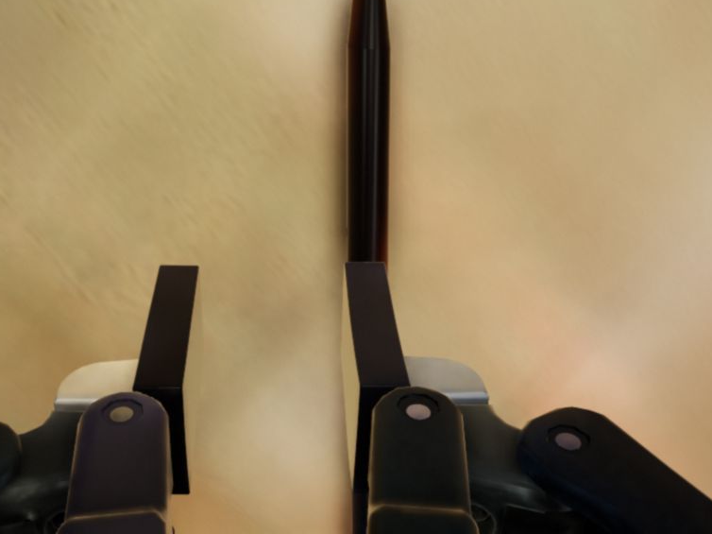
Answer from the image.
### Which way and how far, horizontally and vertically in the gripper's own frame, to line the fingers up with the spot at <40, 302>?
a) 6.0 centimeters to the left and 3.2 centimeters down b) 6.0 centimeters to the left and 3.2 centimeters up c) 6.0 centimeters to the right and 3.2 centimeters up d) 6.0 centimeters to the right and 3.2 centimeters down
a

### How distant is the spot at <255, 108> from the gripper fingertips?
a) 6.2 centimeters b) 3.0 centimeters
a

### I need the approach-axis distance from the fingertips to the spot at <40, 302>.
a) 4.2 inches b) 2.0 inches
b

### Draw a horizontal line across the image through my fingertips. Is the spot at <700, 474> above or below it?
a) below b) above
a

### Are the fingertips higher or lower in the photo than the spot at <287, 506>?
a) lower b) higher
b

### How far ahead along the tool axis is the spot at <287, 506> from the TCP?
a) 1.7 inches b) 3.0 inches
a

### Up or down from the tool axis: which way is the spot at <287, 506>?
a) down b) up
a

